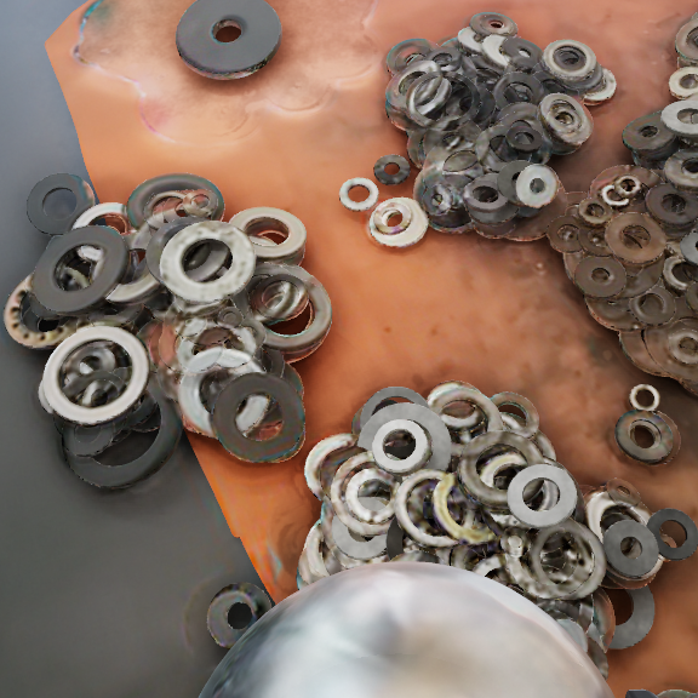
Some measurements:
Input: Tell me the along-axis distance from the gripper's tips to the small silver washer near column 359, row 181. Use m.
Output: 0.152 m.
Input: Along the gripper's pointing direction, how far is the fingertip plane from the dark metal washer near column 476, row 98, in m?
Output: 0.163 m.
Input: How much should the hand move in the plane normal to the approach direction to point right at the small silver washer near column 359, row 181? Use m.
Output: 0.020 m left; 0.056 m up.
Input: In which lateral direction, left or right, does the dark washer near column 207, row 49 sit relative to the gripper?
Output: Left.
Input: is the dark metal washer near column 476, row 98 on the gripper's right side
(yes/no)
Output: Yes.
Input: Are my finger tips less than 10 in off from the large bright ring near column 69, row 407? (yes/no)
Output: Yes.
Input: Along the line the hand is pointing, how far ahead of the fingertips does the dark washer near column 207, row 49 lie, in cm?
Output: 18.5 cm.
